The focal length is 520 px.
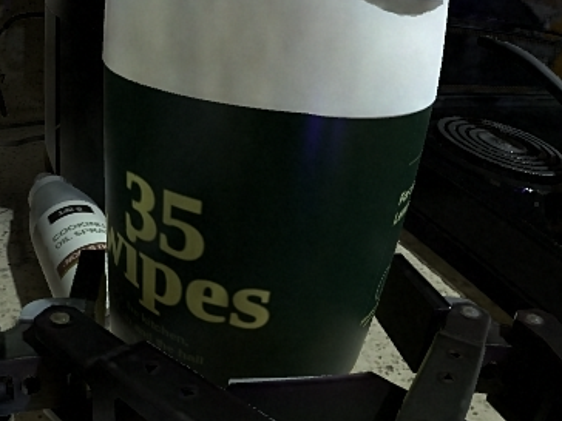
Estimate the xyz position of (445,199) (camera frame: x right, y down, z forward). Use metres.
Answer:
(0.134, -0.008, 0.407)

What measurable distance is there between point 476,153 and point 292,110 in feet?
1.363

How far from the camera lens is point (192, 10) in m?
0.087

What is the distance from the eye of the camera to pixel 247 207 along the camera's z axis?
4.01 inches

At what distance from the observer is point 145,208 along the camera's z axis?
11.0 centimetres

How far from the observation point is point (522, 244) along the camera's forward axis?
346mm

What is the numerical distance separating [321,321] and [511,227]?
0.921 feet

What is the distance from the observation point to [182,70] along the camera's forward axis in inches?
3.63

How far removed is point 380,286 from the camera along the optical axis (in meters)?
0.136

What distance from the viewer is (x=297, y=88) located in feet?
0.298

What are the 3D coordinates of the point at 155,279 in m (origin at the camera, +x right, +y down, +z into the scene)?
(-0.029, 0.016, 0.118)

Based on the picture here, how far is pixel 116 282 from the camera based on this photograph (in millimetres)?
132

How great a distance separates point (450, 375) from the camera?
0.095m

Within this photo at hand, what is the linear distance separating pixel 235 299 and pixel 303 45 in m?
0.056

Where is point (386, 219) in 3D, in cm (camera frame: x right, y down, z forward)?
(2.4, 0.2, 11.8)
